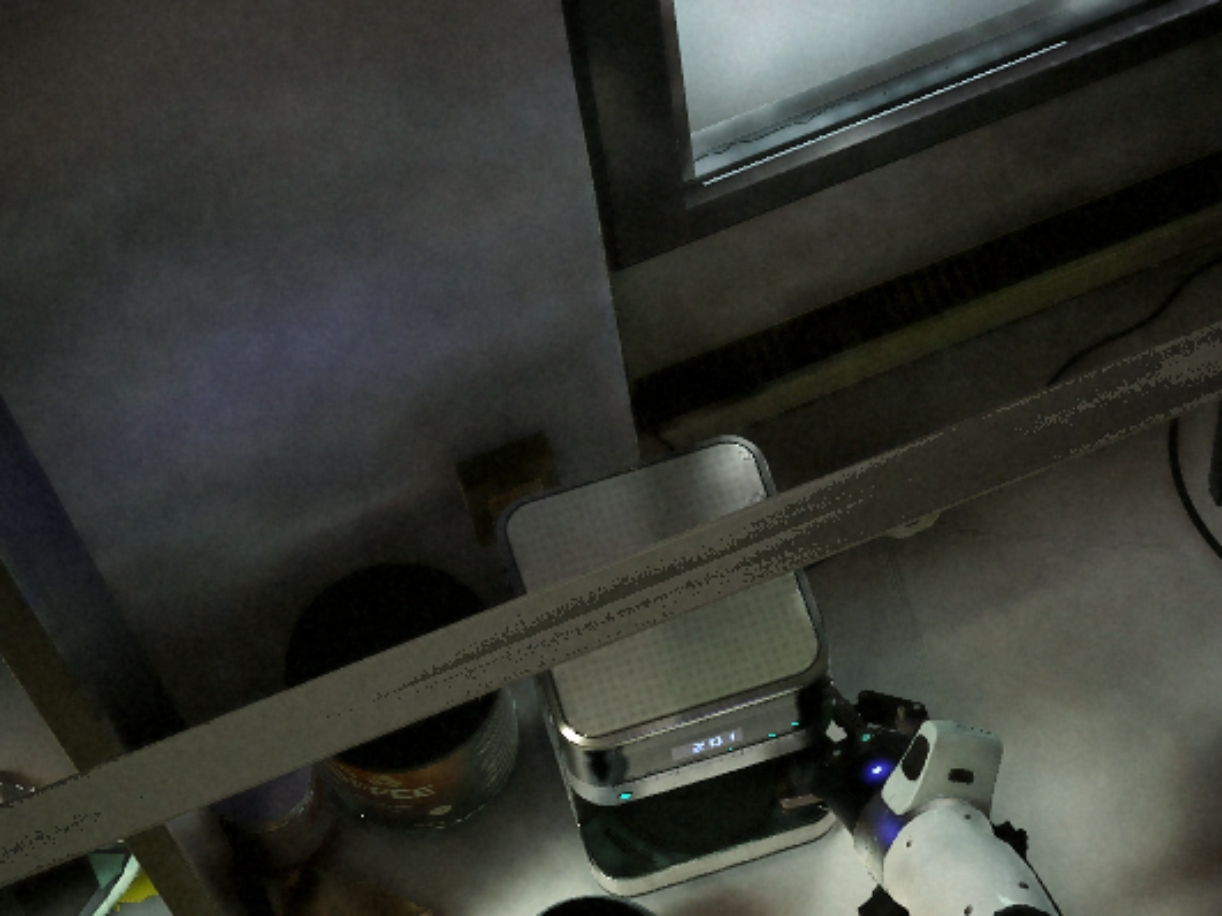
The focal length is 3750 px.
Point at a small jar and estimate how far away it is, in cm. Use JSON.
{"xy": [261, 855], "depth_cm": 291.4}
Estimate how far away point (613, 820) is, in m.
2.920
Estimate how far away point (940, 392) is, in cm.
323.4
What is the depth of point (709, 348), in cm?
310.2
